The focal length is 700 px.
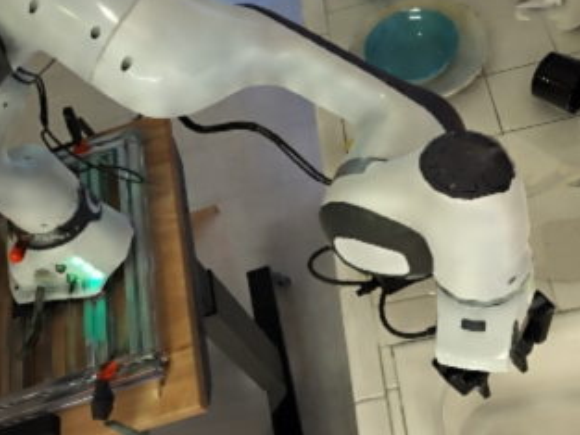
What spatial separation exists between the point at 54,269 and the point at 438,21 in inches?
28.12

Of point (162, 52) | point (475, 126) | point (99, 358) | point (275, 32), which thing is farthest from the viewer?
point (99, 358)

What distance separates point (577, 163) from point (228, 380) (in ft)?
4.084

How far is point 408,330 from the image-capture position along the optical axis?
882mm

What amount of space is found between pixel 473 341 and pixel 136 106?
0.342 meters

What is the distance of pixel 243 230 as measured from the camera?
7.042ft

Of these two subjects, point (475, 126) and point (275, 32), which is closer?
point (275, 32)

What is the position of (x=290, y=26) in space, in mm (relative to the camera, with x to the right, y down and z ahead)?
(1, -168, 612)

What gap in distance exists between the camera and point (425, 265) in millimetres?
575

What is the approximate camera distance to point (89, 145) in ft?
4.318

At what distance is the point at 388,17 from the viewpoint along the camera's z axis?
3.556 ft

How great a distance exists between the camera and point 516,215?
527 millimetres

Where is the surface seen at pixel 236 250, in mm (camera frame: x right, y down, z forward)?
(-158, 99, 2118)

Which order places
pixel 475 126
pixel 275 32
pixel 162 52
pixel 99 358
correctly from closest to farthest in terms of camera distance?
pixel 162 52 < pixel 275 32 < pixel 475 126 < pixel 99 358

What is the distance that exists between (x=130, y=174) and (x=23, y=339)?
0.327 m

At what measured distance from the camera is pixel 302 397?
1.835m

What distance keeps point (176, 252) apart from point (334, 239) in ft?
2.092

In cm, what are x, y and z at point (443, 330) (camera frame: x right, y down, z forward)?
(13.4, 9.8, 60.4)

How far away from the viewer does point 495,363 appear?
1.900ft

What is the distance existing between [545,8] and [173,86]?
29.60 inches

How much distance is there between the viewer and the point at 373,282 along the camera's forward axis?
0.702 m
